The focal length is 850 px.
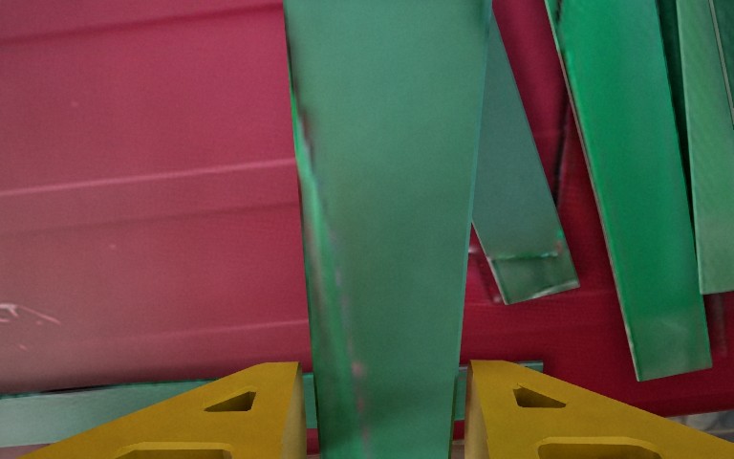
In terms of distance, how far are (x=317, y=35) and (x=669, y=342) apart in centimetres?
13.7

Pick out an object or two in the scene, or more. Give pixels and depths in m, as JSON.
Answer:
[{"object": "green strip", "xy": [595, 57], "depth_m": 0.142}]

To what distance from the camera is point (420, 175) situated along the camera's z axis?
75 millimetres

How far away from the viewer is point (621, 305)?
0.571 feet

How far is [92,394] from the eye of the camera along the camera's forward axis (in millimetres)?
190

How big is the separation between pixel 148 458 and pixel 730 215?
11.9 cm

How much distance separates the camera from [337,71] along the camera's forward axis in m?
0.069

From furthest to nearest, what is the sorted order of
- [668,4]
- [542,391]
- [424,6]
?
[668,4]
[542,391]
[424,6]

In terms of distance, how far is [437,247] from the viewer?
8.0 centimetres

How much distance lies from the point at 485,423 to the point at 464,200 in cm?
2.1

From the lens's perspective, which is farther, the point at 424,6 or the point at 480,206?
the point at 480,206

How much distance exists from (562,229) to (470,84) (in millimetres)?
101

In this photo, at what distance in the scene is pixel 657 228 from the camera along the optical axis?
0.534 feet

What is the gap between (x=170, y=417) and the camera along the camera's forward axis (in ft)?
0.266

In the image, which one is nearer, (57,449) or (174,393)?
(57,449)

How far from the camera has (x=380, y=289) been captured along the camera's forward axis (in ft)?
0.275

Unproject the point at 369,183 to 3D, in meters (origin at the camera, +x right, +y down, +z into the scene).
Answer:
(0.000, -0.004, 0.076)

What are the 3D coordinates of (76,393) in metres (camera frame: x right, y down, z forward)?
(-0.065, 0.037, 0.189)
